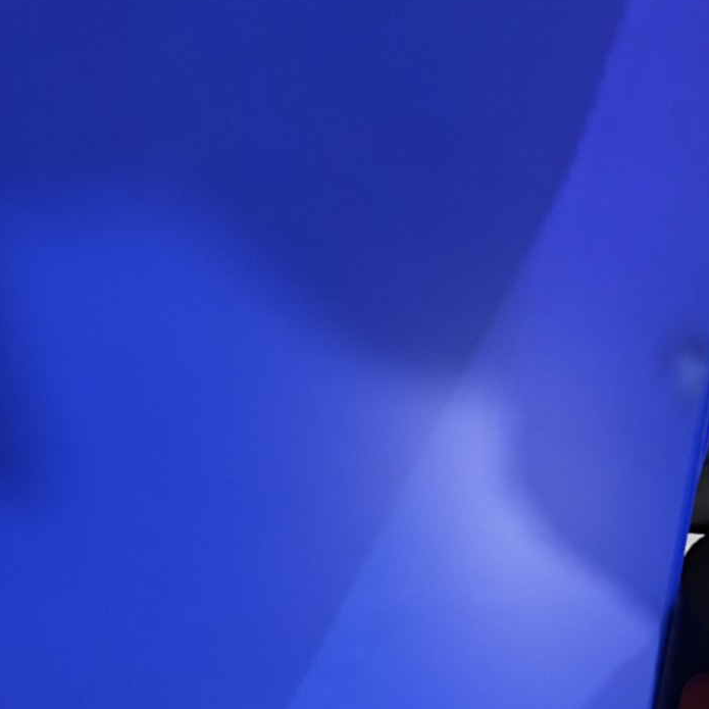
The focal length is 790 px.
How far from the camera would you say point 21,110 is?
0.244 ft

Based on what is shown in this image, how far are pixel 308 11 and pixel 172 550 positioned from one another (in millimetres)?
63

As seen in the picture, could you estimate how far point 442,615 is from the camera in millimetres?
103

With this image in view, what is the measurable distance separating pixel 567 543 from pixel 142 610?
0.05 metres

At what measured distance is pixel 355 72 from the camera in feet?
0.24

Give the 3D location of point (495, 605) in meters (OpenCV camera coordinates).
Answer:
(0.018, 0.032, 0.102)

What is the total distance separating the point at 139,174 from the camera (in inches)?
3.04

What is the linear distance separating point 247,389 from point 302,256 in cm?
1.7

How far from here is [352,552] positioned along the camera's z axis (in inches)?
3.86

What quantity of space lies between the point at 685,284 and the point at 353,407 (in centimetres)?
3.8

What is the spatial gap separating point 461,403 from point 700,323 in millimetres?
27

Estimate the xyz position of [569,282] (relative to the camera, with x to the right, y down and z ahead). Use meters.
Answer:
(0.023, -0.008, 0.083)

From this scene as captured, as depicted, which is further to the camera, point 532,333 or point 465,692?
point 465,692

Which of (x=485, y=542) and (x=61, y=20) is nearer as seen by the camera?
(x=61, y=20)

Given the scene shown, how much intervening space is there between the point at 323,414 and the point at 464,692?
4.7cm

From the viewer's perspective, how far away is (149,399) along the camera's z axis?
0.09 meters

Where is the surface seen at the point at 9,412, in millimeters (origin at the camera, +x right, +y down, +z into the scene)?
(-38, 6, 88)

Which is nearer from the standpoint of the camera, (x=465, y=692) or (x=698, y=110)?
(x=698, y=110)

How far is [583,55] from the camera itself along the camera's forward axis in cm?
7.3

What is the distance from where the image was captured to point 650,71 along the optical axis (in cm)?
7.4

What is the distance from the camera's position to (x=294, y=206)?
0.08 meters
